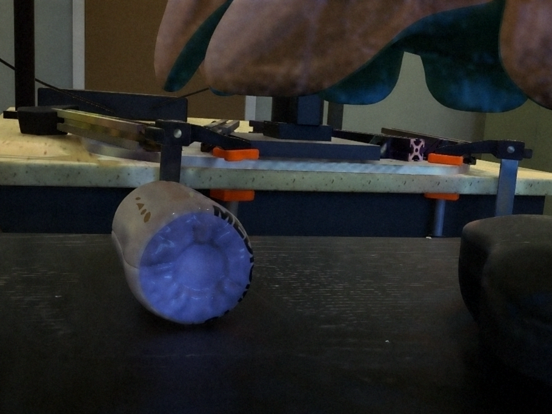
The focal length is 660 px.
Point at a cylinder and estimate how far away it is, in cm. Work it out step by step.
Location: (176, 271)
Edge pixels: (124, 273), (243, 227)
Span in pixels = sqrt((243 - 124)^2 + (273 - 227)^2) = 128 px
Real span: about 5.0 cm
Depth = focal length * real span / span in pixels = 660 * 5.0 / 128 = 25.8 cm
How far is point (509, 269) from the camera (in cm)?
21.5
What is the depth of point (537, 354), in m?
0.18
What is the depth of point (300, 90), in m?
0.13
